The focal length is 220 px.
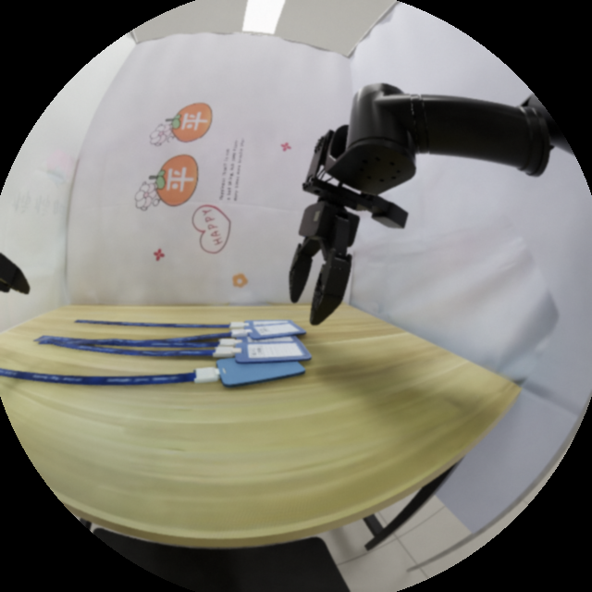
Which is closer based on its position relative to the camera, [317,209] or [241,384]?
[241,384]

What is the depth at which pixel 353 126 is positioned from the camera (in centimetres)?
16.9

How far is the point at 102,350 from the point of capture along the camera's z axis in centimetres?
24.3

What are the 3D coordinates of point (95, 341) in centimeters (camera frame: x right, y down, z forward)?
(-35.3, 8.1, 25.7)

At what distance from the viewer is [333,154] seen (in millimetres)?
222

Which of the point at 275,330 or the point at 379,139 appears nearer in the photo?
the point at 379,139

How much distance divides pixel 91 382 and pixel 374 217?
0.474 metres

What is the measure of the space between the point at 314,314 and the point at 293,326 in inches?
7.46

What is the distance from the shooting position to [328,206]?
9.69 inches

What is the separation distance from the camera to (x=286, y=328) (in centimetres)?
42.3

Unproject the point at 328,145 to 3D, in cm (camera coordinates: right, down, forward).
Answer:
(4.4, -20.0, 23.6)

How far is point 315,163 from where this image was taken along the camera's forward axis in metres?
0.254

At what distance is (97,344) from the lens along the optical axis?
257 millimetres

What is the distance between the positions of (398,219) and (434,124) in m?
0.173

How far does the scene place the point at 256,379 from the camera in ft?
0.786

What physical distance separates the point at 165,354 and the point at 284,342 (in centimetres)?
19.2
